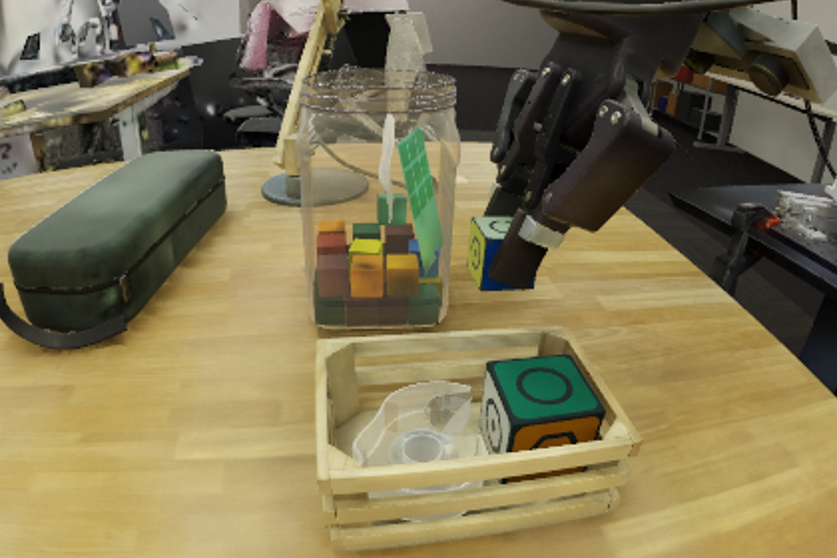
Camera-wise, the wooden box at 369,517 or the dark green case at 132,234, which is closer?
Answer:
The wooden box.
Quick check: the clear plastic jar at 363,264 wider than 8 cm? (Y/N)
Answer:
Y.
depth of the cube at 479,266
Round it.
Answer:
27 cm.
